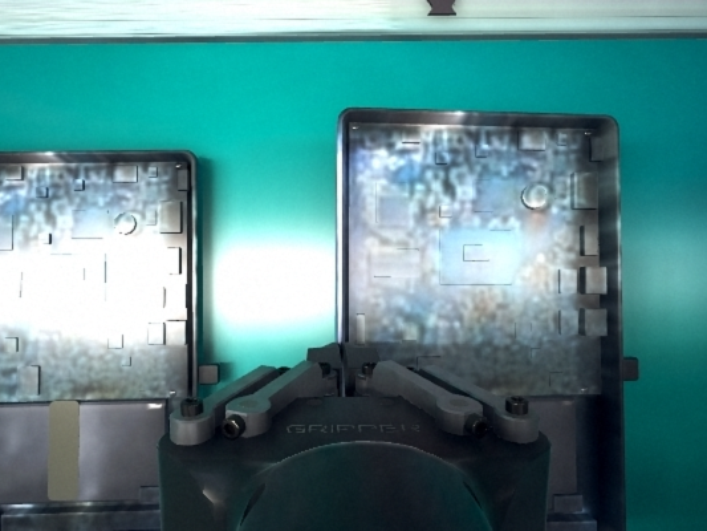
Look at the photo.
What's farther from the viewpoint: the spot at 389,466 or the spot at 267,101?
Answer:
spot at 267,101
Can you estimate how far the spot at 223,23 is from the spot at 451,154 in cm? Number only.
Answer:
15.8
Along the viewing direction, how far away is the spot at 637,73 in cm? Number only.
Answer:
30.4
